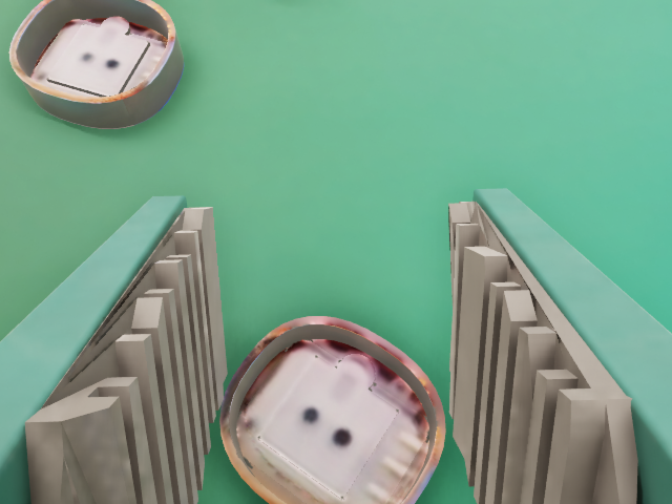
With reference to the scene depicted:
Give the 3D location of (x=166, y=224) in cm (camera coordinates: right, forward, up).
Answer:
(-1.8, 6.9, 0.3)

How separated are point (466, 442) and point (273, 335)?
0.108 ft

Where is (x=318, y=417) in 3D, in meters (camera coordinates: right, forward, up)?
(-0.002, 0.090, -0.023)

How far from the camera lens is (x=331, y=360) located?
94 mm

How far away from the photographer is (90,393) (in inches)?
1.61

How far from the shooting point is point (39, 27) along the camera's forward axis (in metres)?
0.121

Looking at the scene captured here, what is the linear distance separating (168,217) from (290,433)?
1.41 inches

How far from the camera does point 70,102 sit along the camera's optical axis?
0.112m

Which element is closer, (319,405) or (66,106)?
(319,405)

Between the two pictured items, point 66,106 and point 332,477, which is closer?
point 332,477

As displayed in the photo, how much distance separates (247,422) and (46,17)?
85mm

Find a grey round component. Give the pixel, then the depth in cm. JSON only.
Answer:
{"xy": [309, 424], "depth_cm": 8.9}

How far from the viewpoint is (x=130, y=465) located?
4.4 centimetres

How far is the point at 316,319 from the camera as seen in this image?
0.091 metres

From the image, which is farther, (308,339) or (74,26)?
(74,26)

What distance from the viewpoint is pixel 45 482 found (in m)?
0.037

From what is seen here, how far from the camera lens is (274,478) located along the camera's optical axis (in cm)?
8.7
